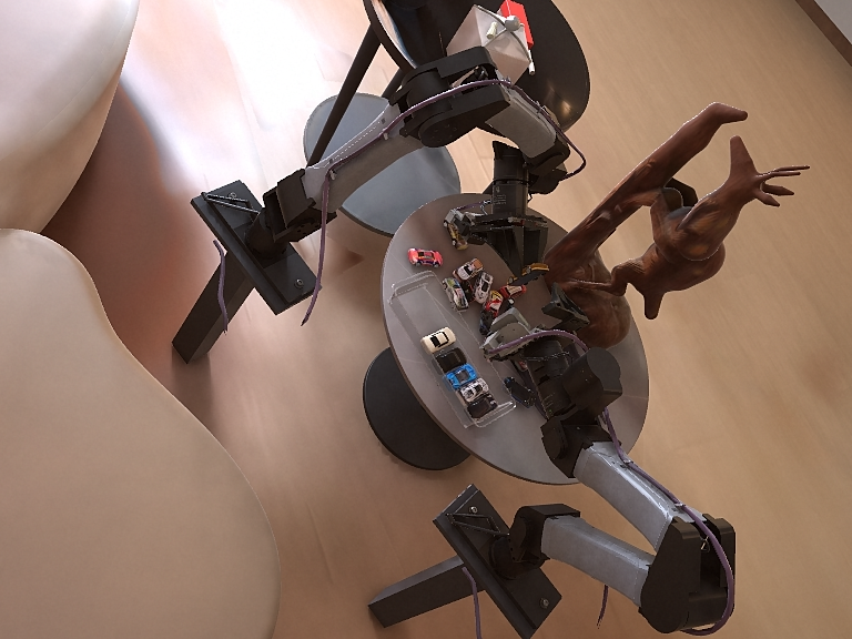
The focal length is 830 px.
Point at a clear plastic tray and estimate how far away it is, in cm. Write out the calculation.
Location: (427, 312)
Endpoints: (406, 278), (493, 421)
Span in the image = sqrt((493 - 406)^2 + (421 - 278)^2) = 167 px
True span: about 28.0 cm
Depth = focal length * true span / span in the image = 830 * 28.0 / 167 = 139.2 cm
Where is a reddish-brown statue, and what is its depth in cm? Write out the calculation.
Location: (686, 240)
Endpoints: (622, 178), (715, 274)
Span in the image = sqrt((715 - 622)^2 + (274 - 178)^2) = 134 px
True span: about 23.2 cm
Depth = focal length * true span / span in the image = 830 * 23.2 / 134 = 143.7 cm
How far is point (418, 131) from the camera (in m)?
1.096
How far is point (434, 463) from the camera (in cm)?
175.8
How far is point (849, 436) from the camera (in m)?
2.606
